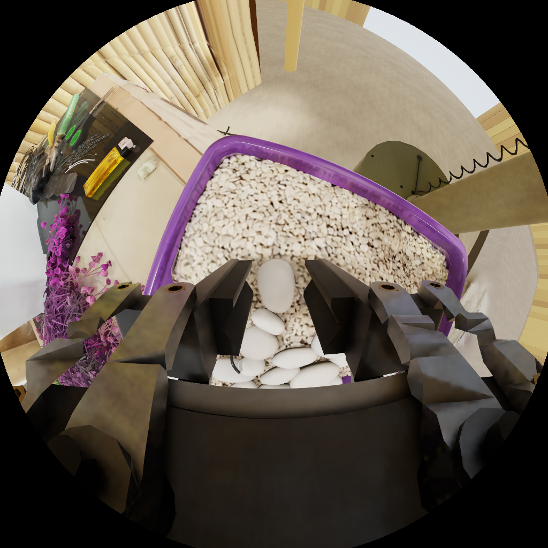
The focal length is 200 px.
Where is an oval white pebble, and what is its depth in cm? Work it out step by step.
Location: (280, 295)
Opposite edges: (276, 257), (276, 312)
Size in the image = 312 - 257 = 55 px
Physical size: about 3.2 cm
Distance = focal length * physical size / size in the image = 200 * 3.2 / 55 = 11.6 cm
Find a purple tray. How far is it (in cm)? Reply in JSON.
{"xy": [211, 154], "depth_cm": 11.1}
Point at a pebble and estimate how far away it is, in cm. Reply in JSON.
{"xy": [286, 359], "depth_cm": 12.2}
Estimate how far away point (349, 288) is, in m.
0.062
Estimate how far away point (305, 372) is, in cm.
12.4
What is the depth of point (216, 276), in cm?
7.4
